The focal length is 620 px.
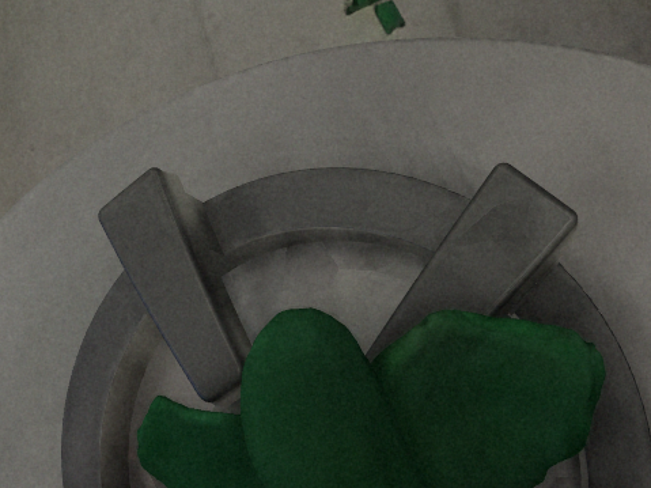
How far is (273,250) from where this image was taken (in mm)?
139

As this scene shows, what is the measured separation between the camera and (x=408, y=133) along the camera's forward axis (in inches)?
5.34

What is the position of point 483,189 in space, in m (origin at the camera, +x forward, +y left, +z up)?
(0.101, -0.026, 0.009)

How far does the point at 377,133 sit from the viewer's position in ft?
0.453

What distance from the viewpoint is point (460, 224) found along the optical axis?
0.102 meters

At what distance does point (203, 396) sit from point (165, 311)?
0.058ft

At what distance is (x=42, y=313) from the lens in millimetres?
158

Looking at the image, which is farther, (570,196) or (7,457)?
(7,457)

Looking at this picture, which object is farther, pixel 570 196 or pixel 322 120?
pixel 322 120

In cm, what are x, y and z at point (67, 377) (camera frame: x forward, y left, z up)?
(15.2, 6.9, -3.3)

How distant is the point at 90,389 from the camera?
0.135 meters

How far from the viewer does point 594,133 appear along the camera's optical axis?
0.123 metres

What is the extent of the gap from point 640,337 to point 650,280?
12 mm

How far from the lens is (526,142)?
12.7 cm

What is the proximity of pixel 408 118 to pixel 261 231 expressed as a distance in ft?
0.135

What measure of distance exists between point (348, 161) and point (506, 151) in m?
0.035
